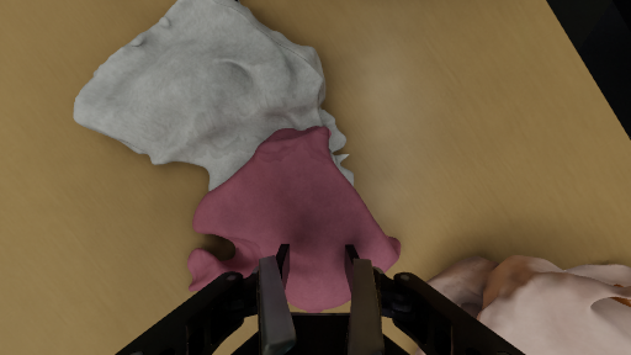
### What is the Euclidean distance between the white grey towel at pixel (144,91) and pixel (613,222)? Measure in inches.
Close to 19.7 inches.

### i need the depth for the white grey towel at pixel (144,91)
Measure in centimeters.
It's 17.5 centimeters away.

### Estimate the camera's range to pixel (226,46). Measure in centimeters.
Around 17.3 centimeters.

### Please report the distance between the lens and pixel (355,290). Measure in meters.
I'd say 0.088 meters.

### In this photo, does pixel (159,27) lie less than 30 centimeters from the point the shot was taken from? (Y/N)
Y.

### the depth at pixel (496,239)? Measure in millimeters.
Estimated at 229 millimeters.

